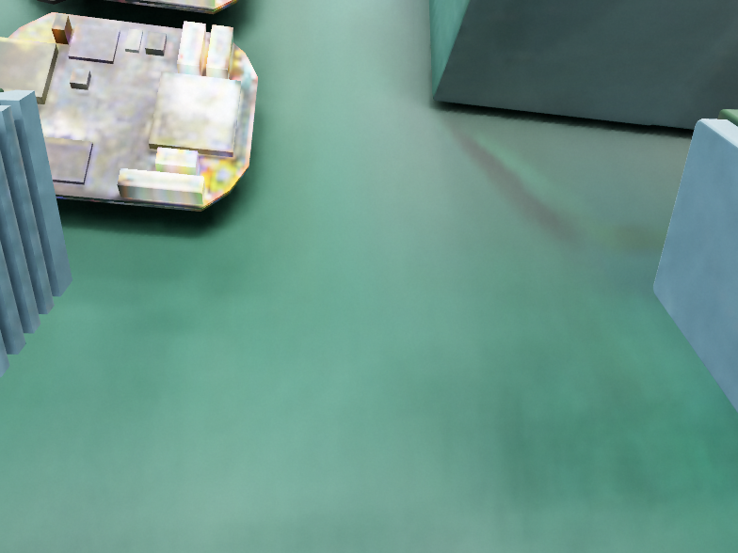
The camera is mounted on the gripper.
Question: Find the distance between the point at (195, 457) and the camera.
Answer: Approx. 14.1cm.

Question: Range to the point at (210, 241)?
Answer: Approx. 16.1cm.

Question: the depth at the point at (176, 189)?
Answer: Approx. 14.3cm.

